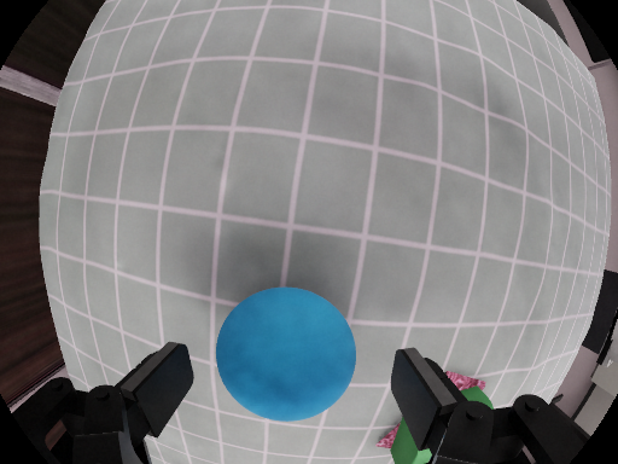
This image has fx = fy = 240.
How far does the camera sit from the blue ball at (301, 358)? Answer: Roughly 6.9 centimetres.
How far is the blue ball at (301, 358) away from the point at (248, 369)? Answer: Roughly 1.8 centimetres.
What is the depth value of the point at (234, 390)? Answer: Roughly 7.1 centimetres.
